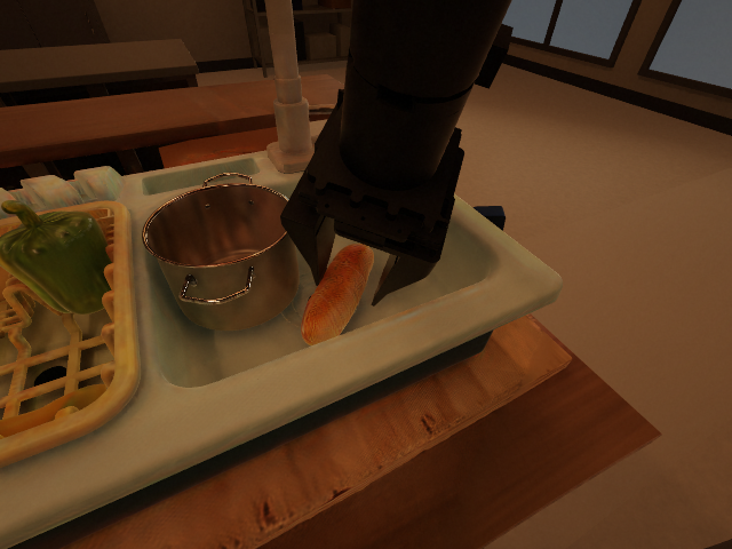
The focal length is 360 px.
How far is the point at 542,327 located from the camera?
1.014 feet

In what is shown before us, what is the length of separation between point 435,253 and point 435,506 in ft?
0.482

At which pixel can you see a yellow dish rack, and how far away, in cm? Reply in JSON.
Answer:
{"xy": [128, 368], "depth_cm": 15.6}

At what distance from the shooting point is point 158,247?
24.3 cm

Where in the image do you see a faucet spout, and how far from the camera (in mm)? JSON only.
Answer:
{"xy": [300, 138], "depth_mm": 313}

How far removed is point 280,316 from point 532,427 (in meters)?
0.192

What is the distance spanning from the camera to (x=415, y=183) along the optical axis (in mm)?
189

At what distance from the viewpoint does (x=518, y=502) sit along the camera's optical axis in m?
0.211

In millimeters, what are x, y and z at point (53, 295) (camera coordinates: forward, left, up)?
(208, 182, -12)

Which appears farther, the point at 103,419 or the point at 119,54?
the point at 119,54

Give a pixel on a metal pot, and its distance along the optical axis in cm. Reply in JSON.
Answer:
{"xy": [241, 268], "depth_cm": 21.6}

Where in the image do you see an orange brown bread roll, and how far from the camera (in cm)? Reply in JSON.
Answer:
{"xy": [347, 292], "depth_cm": 24.9}

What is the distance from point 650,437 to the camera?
24.0 centimetres

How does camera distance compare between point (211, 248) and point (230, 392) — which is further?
point (211, 248)

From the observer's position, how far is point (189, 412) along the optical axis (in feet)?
0.494

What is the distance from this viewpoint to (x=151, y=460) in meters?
0.136

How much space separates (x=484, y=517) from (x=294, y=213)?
0.204 m

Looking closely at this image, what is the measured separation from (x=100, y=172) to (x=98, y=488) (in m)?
0.229

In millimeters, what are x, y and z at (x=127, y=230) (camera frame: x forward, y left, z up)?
(233, 155, 29)

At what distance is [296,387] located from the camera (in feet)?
0.524

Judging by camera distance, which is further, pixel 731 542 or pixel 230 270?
pixel 731 542
